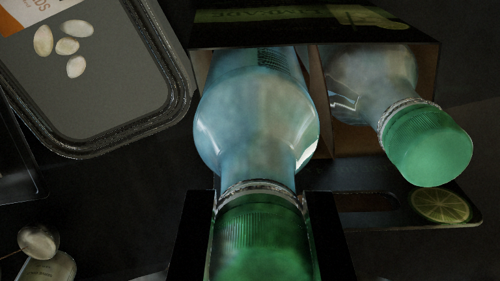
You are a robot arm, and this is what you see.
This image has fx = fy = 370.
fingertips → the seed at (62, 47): 22 cm
